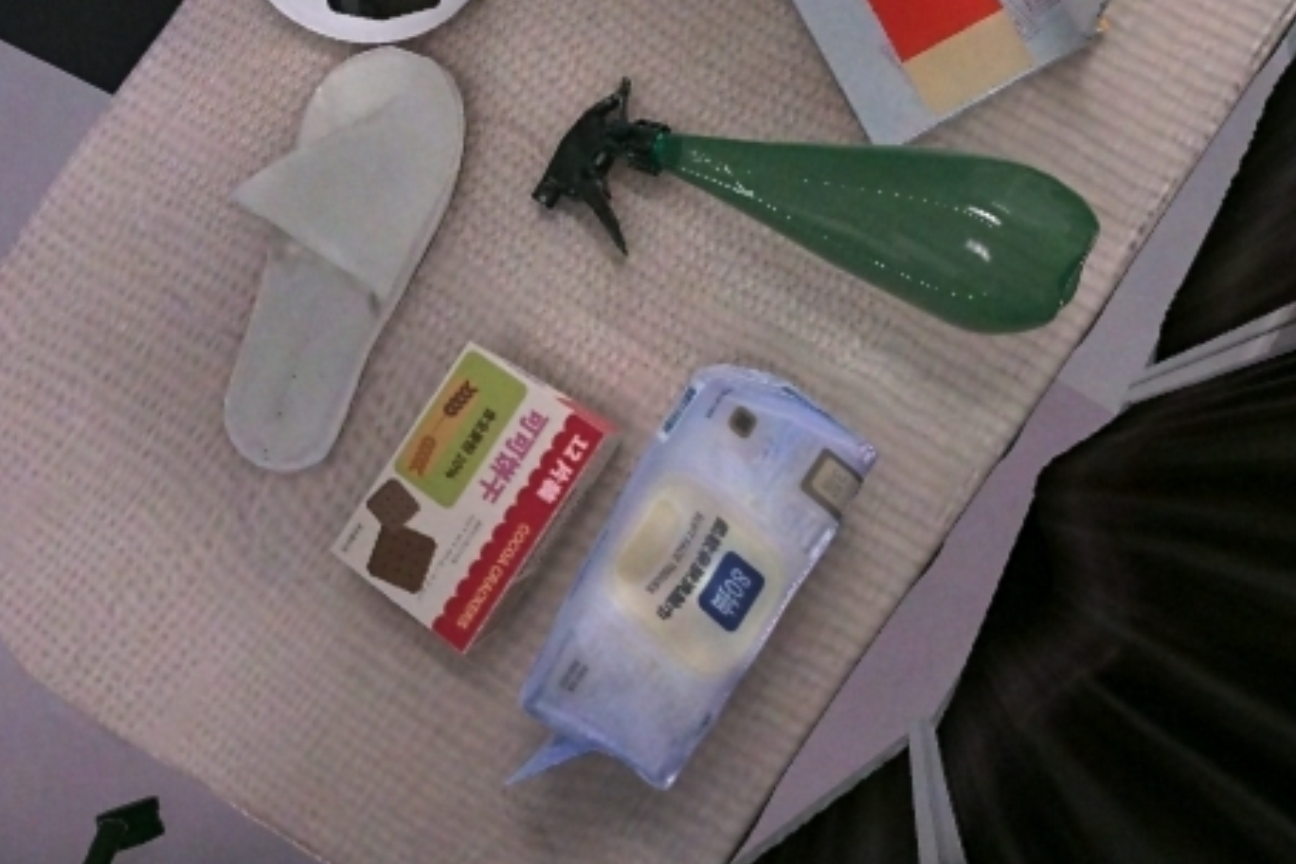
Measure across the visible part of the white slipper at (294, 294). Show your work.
True span ~ 26.3 cm
Opposite edges: (228, 434), (411, 52)
Span in the image = sqrt((411 - 228)**2 + (434 - 52)**2) = 424 px
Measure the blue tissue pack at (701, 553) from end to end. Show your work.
True span ~ 20.8 cm
Opposite edges: (582, 752), (798, 392)
Span in the image = sqrt((798 - 582)**2 + (752 - 392)**2) = 420 px
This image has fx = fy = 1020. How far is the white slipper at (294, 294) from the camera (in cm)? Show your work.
Depth = focal length * true span / span in the image = 1020 * 26.3 / 424 = 63.3 cm
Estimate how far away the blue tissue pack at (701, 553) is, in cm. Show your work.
Depth = focal length * true span / span in the image = 1020 * 20.8 / 420 = 50.5 cm
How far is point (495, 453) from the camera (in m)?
0.57
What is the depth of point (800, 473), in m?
0.51
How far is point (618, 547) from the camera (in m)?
0.51
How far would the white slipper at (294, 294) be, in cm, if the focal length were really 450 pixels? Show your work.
Depth = focal length * true span / span in the image = 450 * 26.3 / 424 = 27.9 cm
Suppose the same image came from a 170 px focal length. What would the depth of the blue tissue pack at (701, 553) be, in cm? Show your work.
Depth = focal length * true span / span in the image = 170 * 20.8 / 420 = 8.4 cm
